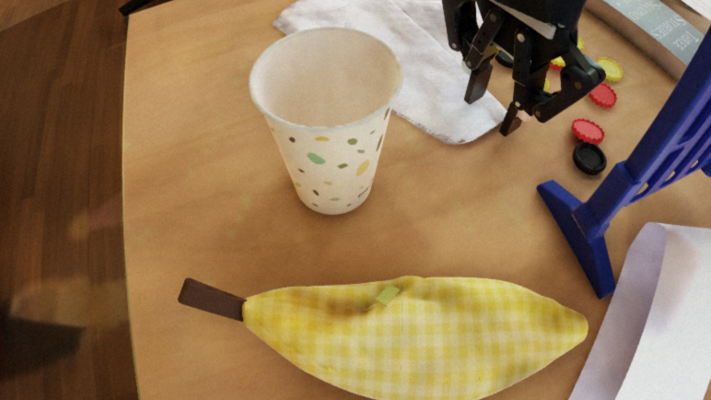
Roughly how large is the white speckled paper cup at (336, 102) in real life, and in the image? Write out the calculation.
Actual size: about 10.8 cm
Endpoints: (302, 30), (373, 178)
Apparent size = sqrt((373 - 302)^2 + (178 - 30)^2) = 164 px
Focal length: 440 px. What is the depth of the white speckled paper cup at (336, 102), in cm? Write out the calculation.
Depth = focal length * actual size / apparent size = 440 * 10.8 / 164 = 29.0 cm
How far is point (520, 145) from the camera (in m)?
0.34
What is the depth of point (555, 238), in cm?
29.2
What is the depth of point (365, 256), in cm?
30.3
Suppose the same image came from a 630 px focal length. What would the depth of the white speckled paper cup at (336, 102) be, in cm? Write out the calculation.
Depth = focal length * actual size / apparent size = 630 * 10.8 / 164 = 41.5 cm
